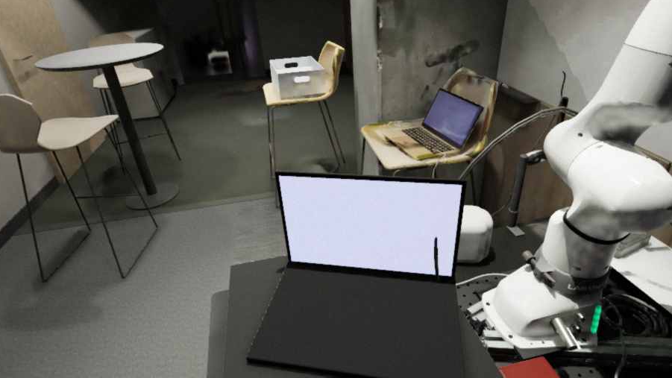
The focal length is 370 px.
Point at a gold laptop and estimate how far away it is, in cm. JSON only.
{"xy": [454, 127], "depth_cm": 159.0}
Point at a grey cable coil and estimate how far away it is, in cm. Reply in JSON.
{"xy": [626, 302], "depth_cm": 81.0}
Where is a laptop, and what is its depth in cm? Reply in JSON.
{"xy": [351, 256], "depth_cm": 77.6}
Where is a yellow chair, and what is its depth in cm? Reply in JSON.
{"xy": [332, 86], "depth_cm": 225.6}
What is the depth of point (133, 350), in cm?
163.7
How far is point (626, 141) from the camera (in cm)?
59.5
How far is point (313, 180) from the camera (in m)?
0.704
